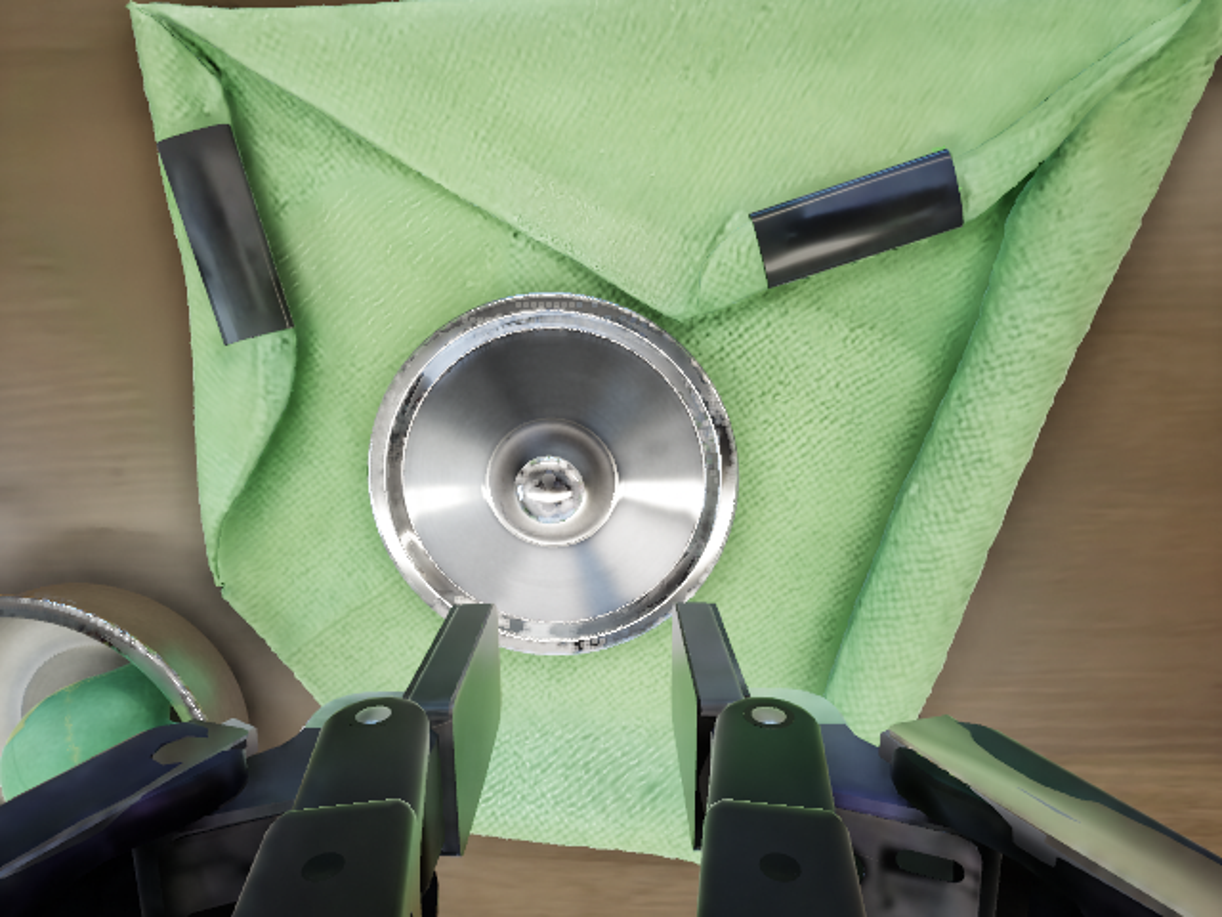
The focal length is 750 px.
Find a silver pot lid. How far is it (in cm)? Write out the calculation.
Pixel: (527, 449)
Edge pixels: (387, 389), (720, 555)
Span in pixels = √((720 − 387)² + (555 − 389)²) = 372 px
True span ≈ 9.7 cm
Depth = focal length × true span / span in pixels = 750 × 9.7 / 372 = 19.6 cm
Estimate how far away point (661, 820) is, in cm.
20.9
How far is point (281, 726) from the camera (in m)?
0.22
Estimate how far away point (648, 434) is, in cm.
19.6
